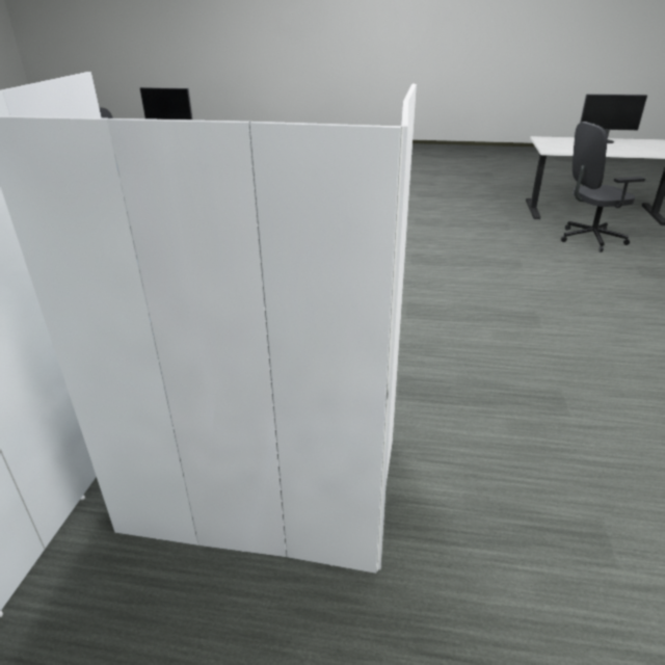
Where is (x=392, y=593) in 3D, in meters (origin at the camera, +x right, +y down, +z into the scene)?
(0.245, 1.072, 2.221)

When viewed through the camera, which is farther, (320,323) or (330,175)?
(320,323)

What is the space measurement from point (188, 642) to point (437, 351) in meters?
2.354

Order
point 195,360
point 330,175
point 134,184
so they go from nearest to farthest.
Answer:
point 330,175, point 134,184, point 195,360

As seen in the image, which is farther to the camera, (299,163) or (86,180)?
(86,180)

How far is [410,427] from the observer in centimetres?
308.0

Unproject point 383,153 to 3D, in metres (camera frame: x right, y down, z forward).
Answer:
(0.132, -0.460, 1.389)

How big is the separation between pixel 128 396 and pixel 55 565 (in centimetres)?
95.4

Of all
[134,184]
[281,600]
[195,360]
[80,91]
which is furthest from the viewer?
[80,91]

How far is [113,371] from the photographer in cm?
195.1

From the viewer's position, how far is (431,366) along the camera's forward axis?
11.783 feet

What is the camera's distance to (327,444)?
1960 millimetres

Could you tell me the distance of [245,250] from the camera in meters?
1.616

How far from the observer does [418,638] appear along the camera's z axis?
206.5 centimetres

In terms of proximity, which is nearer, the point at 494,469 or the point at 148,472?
the point at 148,472

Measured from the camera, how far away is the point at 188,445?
2.089 meters

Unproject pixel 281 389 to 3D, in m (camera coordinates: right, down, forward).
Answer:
(-0.178, 0.196, 1.870)

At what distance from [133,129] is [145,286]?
0.485 m

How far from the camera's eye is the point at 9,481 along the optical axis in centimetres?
215.7

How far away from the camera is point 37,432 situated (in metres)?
2.300

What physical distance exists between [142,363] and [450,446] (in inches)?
68.88

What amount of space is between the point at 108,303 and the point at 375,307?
2.918 ft

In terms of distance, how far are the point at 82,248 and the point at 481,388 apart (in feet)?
8.143
